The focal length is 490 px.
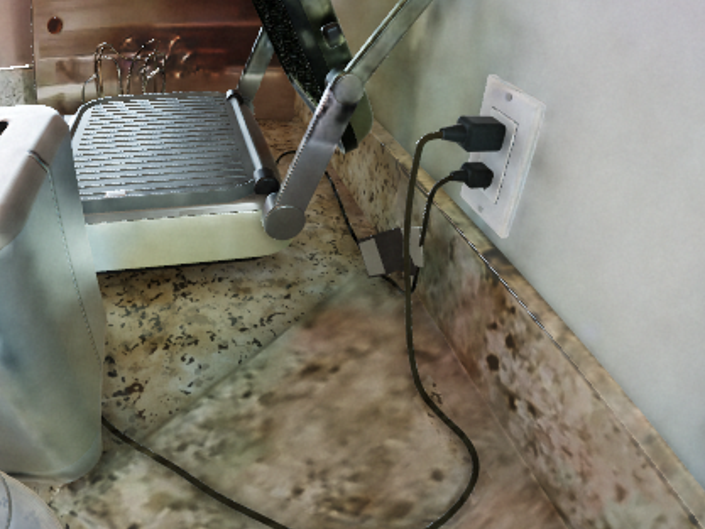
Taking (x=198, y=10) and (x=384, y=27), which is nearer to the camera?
(x=384, y=27)

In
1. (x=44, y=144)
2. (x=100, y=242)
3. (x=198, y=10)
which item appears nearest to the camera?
(x=44, y=144)

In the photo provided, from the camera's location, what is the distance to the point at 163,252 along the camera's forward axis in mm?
432

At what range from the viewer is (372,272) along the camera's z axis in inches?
18.25

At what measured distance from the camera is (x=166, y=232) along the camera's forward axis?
42.4 centimetres

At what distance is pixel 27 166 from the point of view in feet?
0.718

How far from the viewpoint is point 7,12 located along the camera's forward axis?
637mm

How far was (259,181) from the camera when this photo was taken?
441mm

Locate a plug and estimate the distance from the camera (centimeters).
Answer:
[482, 129], 32.7 centimeters

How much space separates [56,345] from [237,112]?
0.424 meters

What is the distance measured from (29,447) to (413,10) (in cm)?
41.9

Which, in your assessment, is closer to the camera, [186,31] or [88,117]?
[88,117]

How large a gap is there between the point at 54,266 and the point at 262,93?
61.7 cm

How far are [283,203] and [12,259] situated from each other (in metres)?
0.268

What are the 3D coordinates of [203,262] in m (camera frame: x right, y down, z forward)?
(-0.144, 0.000, 0.462)

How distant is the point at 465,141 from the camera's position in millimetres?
333

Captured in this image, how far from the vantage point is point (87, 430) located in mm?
275

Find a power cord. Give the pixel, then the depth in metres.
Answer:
(406, 250), 0.374 metres

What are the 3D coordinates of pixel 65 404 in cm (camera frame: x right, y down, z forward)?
(-16.7, 8.6, 24.8)
